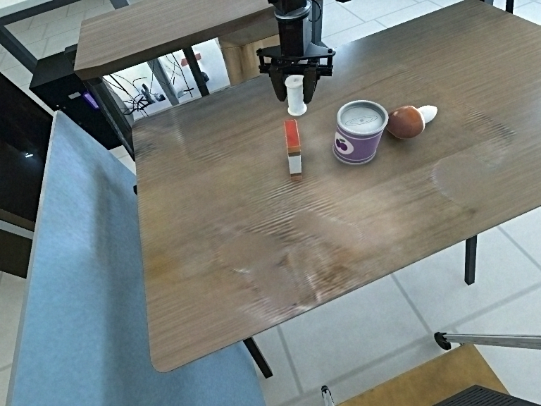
Point x=488, y=380 farther than the mushroom at x=400, y=122 by, in millimeters? Use a full sentence.
Relative to the camera, point x=488, y=380 is deeper than the mushroom at x=400, y=122 by 281 millimetres.
distance from camera to the round can at x=360, y=123, in millimeters? Use a full sentence.
In this image, the depth of the round can at x=360, y=123 is roughly 300 millimetres.
Using depth, how far is point x=384, y=161 from the white spool at x=295, y=103, in millimeters? Use a full sentence.
The white spool at x=295, y=103 lies at a distance from point x=384, y=161 of about 155 millimetres.
What's the camera depth reading for point x=384, y=161, in millimeters? Use a full sentence.
The distance from the camera to point x=384, y=161 is 331 millimetres.
